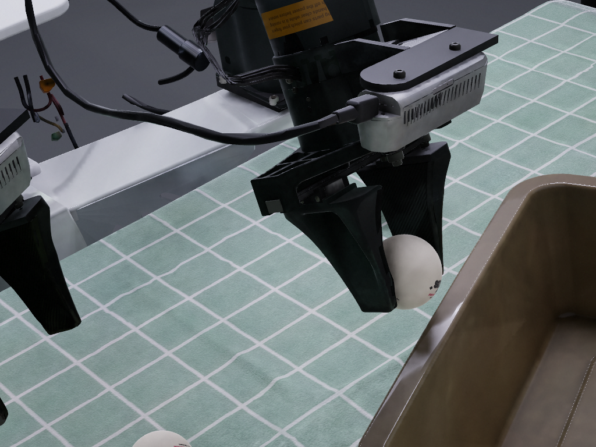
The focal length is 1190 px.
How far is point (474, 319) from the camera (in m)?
0.669
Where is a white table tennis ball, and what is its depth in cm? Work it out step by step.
Position in the image: (419, 273)
Edges: (408, 234), (422, 304)
Size in pixels = √((422 − 408)² + (304 − 234)²) = 71 px
True size ≈ 3.8 cm
Distance from the camera = focal length × true size / size in pixels = 1190 × 3.8 / 71 = 63.7 cm
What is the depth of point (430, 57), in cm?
54.4
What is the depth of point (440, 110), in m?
0.540
